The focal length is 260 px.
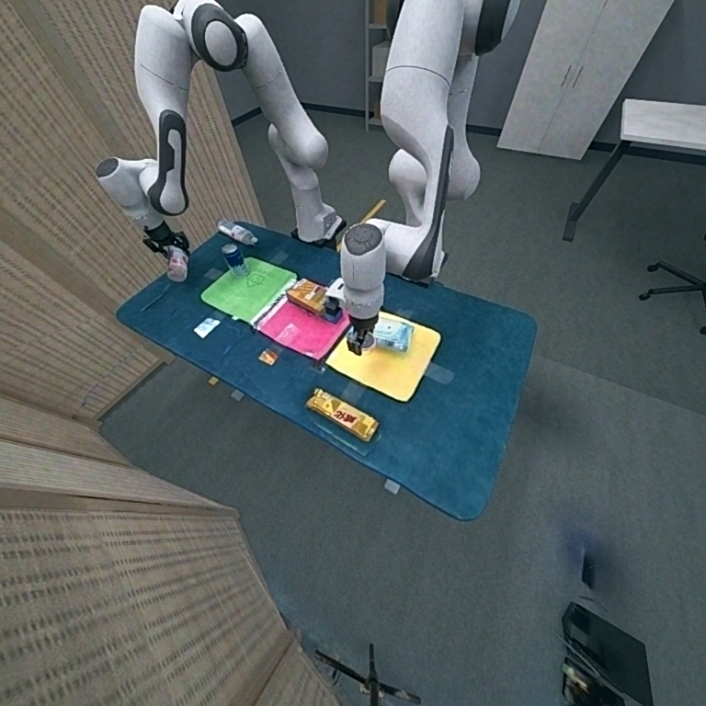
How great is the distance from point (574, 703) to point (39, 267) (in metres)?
2.52

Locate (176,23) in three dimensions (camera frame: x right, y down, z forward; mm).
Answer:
(-397, -739, 594)

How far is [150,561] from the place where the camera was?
2.057ft

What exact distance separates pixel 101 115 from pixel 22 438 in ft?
4.07

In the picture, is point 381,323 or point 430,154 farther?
point 381,323

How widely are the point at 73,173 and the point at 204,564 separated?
1.50 m

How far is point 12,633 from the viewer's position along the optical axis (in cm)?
35.2

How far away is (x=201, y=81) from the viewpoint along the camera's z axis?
3.972ft

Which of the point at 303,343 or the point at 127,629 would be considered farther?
the point at 303,343

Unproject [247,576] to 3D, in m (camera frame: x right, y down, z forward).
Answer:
(-0.391, 0.831, 0.983)

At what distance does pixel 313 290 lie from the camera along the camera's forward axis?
919mm

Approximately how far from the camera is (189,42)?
0.63 m

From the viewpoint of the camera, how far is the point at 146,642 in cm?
50.4

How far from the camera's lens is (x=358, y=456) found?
688 millimetres

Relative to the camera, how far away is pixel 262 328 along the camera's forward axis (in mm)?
931

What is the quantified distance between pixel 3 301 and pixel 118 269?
39.4 cm
